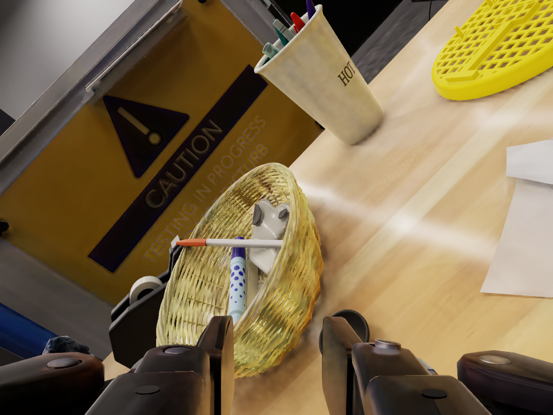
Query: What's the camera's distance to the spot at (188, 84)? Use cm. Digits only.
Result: 115.1
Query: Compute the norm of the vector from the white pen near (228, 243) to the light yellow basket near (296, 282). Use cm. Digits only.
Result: 13.1
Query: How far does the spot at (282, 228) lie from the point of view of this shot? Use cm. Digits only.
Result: 37.2
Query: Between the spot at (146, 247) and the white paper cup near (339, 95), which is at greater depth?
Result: spot at (146, 247)
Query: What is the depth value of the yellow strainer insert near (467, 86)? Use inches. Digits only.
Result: 12.7
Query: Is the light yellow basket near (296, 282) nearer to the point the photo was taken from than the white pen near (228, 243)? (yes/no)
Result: yes
